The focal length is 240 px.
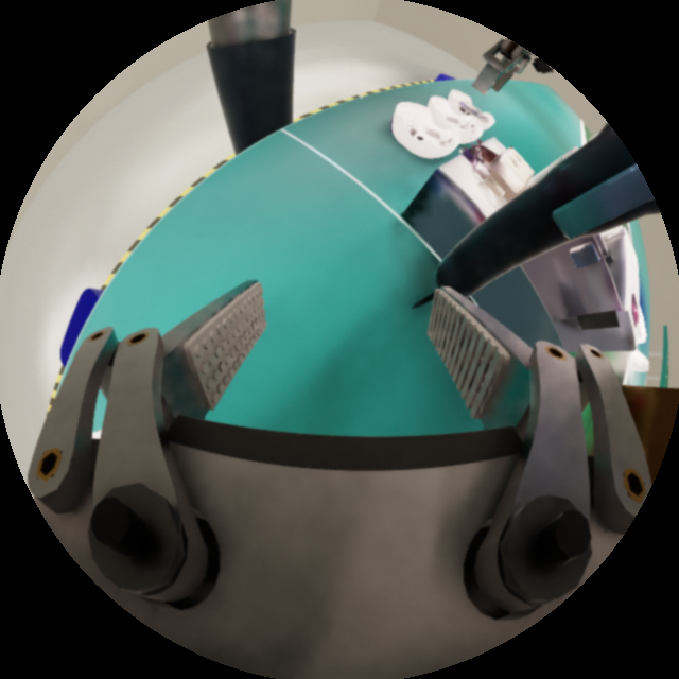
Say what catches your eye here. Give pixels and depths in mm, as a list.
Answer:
- black electric screwdriver (517, 224): 83 mm

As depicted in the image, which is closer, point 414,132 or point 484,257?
point 484,257

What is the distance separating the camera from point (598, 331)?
0.097m

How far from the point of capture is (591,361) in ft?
0.109

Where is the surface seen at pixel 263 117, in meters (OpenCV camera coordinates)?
(-0.147, -0.432, 0.301)

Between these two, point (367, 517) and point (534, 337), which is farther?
point (534, 337)

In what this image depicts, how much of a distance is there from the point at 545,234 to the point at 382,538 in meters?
0.129

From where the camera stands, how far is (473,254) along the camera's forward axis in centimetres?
11.4

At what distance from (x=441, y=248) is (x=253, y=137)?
1.533 feet

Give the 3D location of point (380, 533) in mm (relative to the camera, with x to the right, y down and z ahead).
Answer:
(4, 18, 17)

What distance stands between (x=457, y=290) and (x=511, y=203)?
0.226 ft

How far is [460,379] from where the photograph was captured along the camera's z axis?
68mm

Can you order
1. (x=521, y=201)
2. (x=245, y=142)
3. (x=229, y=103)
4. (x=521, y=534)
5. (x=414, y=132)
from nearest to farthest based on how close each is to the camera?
(x=521, y=534) < (x=521, y=201) < (x=414, y=132) < (x=229, y=103) < (x=245, y=142)

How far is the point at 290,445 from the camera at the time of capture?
2.7 centimetres

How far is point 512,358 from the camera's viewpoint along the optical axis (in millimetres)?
46

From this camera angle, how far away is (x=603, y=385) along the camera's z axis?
2.6 centimetres

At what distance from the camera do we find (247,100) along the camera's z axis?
24.8cm

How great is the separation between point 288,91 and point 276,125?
83mm
